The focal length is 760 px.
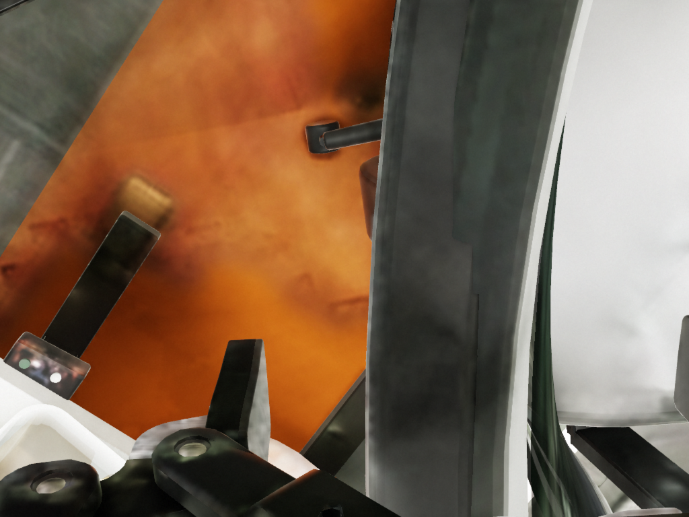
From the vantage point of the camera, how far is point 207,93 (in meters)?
1.179

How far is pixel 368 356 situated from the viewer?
0.456 ft

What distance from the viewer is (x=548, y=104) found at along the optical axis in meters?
0.129

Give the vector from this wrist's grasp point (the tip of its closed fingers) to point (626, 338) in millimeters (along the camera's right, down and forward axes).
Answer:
(233, 55, 524)

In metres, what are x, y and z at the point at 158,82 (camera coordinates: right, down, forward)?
(-0.287, -0.271, 1.169)

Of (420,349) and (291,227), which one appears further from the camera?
(291,227)

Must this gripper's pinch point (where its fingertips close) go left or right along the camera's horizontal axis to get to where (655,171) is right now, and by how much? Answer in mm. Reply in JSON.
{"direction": "right", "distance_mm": 242}

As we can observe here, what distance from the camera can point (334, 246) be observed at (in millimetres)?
1267

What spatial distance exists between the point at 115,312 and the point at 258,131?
15.48 inches

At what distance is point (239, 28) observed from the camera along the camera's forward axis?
115.1 cm

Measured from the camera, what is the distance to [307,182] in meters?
1.231

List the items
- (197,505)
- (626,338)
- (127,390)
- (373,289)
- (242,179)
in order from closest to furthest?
(197,505) < (373,289) < (626,338) < (242,179) < (127,390)

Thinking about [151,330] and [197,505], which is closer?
[197,505]

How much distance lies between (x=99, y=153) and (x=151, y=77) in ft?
0.486

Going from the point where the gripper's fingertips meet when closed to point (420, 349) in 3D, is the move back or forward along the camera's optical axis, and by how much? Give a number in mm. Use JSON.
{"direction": "back", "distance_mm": 35}

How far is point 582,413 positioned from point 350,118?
64.5 cm

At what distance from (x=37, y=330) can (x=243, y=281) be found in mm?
361

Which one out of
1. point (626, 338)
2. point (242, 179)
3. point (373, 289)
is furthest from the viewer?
point (242, 179)

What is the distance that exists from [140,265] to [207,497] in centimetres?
116.7

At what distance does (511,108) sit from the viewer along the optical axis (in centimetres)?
12.5

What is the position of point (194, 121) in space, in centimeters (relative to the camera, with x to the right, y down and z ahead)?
(-23.6, -21.5, 119.0)

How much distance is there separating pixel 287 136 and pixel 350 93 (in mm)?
120

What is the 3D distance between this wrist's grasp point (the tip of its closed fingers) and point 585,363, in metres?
0.575

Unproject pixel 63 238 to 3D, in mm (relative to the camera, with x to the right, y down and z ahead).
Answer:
(-459, -32, 1237)

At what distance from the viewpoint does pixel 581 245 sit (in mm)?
674

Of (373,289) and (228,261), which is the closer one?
(373,289)

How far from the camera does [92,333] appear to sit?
125.1 centimetres
